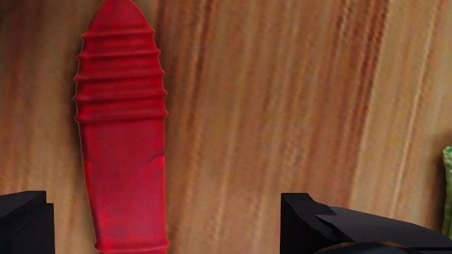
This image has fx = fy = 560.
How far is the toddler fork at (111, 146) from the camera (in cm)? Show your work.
Actual size ≈ 2.2 cm
Endpoints: (80, 147), (164, 146)
Size in the image = √((164 − 80)² + (147 − 146)²) = 84 px
Distance from the camera = focal length × actual size / size in the image = 560 × 2.2 / 84 = 14.7 cm
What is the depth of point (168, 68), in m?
0.151
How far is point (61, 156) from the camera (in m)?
0.157
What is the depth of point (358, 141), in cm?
15.0
